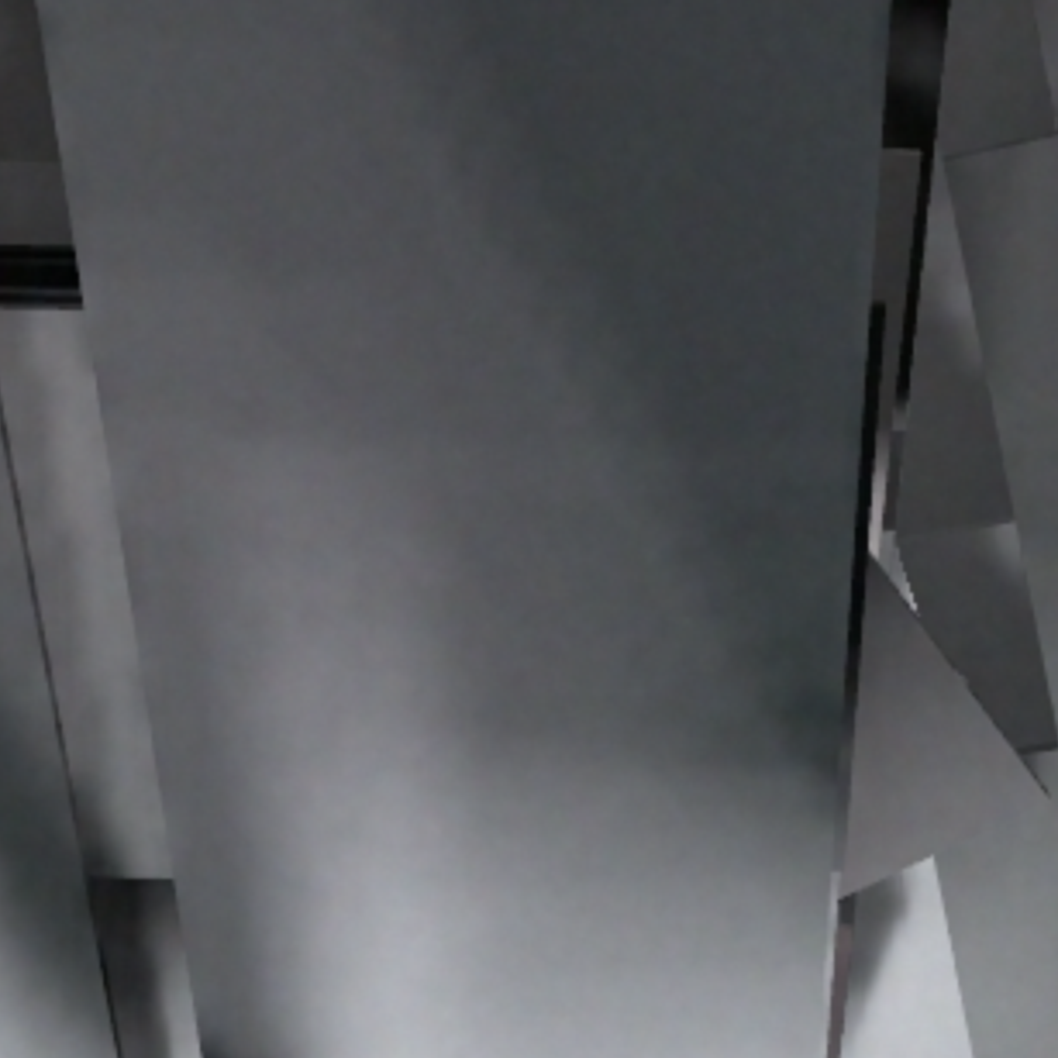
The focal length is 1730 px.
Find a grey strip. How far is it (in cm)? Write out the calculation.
Position in the image: (497, 349)
Endpoints: (117, 522), (854, 529)
Size in the image = sqrt((854 - 117)^2 + (529 - 522)^2) = 737 px
Physical size ≈ 3.6 cm
Distance = focal length * physical size / size in the image = 1730 * 3.6 / 737 = 8.5 cm
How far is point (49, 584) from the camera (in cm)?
8.9
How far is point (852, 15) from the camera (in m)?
0.072
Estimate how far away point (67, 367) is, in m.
0.083
